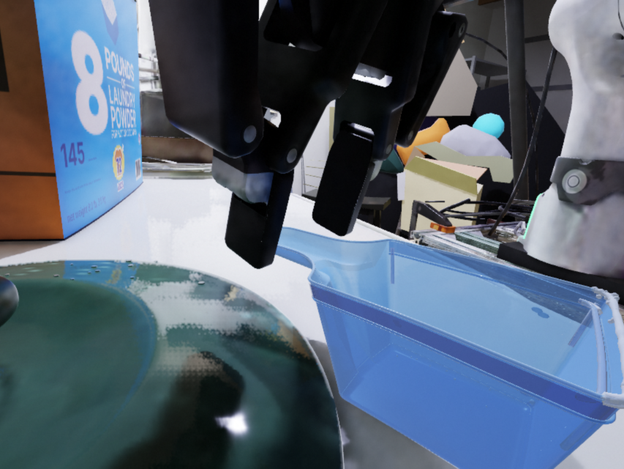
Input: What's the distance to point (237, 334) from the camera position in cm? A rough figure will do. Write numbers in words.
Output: Thirteen centimetres.
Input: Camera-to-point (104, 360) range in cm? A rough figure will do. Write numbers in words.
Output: Eleven centimetres.
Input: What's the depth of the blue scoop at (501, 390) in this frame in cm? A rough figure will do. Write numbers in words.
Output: Eight centimetres.
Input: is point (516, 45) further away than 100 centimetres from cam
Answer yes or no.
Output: No.
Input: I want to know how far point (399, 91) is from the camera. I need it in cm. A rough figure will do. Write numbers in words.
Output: Thirteen centimetres.
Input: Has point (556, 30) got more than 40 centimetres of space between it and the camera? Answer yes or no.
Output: Yes.
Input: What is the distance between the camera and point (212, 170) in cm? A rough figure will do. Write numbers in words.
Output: Eleven centimetres.
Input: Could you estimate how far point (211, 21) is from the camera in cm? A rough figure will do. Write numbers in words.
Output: Seven centimetres.
